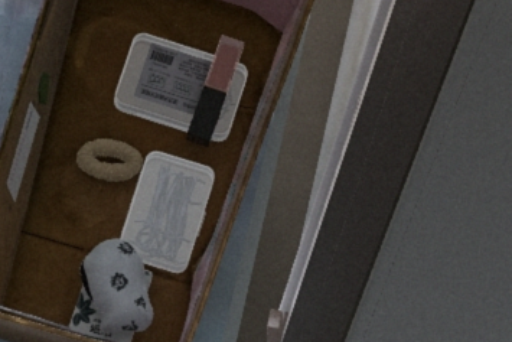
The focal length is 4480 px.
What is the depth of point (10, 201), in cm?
323.3
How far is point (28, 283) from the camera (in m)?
3.266
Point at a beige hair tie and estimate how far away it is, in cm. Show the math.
Position in the image: (136, 158)
Opposite edges: (76, 160), (142, 160)
Span in pixels = 142 − 76 = 66 px
Actual span ≈ 4.8 cm
Depth = focal length × actual span / span in pixels = 4480 × 4.8 / 66 = 325.8 cm
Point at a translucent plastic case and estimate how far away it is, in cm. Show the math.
Position in the image: (179, 186)
Opposite edges: (150, 265), (183, 159)
Span in pixels = √((183 − 150)² + (265 − 159)²) = 111 px
Actual span ≈ 8.2 cm
Depth = focal length × actual span / span in pixels = 4480 × 8.2 / 111 = 331.0 cm
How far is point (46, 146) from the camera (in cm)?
329.6
